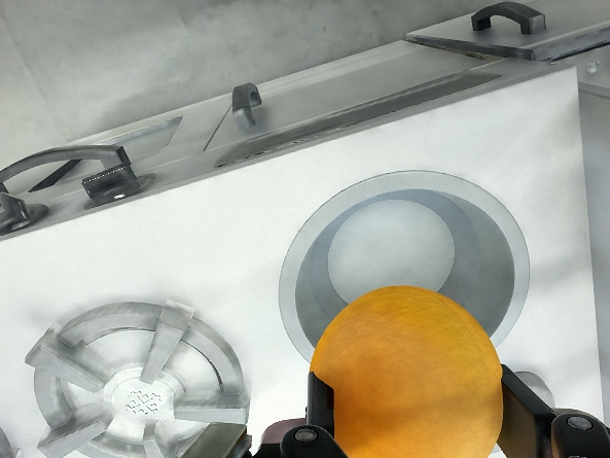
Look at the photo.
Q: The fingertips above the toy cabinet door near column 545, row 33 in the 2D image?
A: no
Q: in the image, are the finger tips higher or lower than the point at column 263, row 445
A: higher
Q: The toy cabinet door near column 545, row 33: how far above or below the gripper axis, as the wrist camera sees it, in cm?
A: 17.9 cm up
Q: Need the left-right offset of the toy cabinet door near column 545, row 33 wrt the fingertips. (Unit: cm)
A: 14.5 cm to the right
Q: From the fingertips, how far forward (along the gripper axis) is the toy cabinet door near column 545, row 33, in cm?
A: about 20.9 cm
